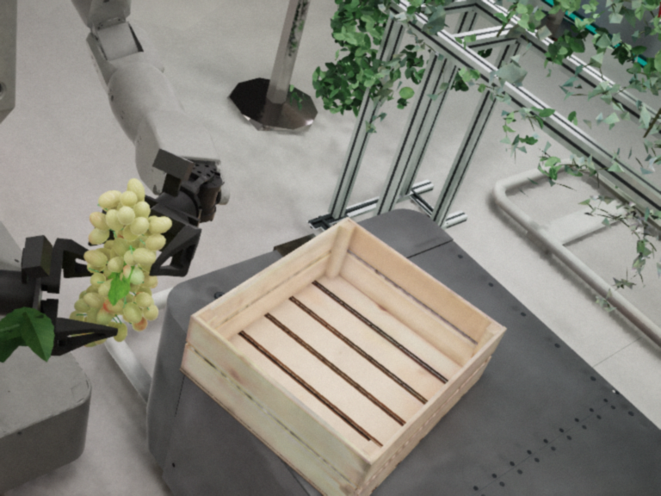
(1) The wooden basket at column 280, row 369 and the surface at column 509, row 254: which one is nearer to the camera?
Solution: the wooden basket at column 280, row 369
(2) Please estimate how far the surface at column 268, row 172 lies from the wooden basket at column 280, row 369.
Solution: 4.4 feet
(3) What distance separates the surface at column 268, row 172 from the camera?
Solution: 9.0 feet
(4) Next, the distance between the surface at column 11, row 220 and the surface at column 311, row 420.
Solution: 4.4 feet
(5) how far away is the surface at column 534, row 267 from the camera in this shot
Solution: 9.0 feet
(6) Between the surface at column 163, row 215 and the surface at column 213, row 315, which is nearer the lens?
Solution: the surface at column 163, row 215
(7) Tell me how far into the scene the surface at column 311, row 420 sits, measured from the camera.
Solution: 4.2 feet
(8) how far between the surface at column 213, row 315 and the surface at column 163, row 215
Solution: 1.2 feet
